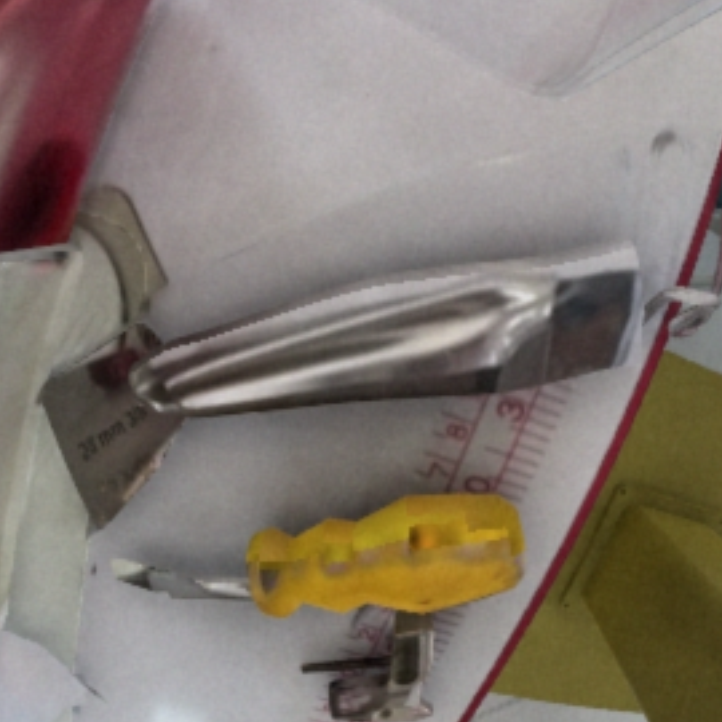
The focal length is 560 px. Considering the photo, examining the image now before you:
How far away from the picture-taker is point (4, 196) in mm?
87

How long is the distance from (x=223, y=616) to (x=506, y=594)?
7.4 cm

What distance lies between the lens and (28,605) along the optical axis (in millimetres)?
139

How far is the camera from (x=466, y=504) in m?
0.110

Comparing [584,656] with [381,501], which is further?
[584,656]

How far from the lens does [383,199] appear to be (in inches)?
4.59

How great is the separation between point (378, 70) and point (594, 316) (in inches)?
2.74

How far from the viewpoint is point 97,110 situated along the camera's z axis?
0.108 metres

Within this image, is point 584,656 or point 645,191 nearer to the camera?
point 645,191

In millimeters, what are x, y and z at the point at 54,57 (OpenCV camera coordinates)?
(-58, -57, 84)

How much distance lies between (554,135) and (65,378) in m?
0.127

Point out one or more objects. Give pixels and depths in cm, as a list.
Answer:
- yellow stubby screwdriver [479, 554]: 10.2 cm

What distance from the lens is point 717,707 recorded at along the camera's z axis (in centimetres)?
31.2

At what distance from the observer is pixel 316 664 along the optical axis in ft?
0.431

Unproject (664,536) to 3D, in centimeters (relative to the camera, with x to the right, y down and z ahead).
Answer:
(31.2, 18.0, 50.0)

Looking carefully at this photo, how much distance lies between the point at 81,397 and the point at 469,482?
9.5cm

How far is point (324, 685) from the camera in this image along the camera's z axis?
0.452ft
